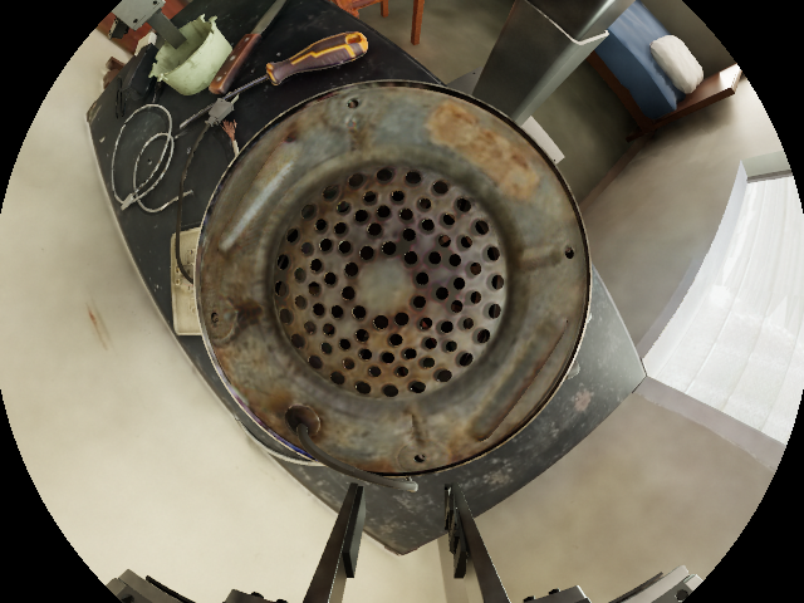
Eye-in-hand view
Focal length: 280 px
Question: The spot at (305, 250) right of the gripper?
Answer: no

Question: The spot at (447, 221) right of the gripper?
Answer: yes

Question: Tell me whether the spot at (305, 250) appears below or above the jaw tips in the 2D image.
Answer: The spot at (305, 250) appears above the jaw tips in the 2D image.

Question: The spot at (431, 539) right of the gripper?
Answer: yes

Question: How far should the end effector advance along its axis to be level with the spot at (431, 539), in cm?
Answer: 18.0cm.

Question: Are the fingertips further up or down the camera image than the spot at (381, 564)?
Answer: In the camera image, the fingertips appear further up.

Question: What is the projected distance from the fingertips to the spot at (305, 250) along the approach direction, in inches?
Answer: Approximately 3.1in.

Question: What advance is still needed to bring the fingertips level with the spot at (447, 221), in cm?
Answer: 0.6cm or so.

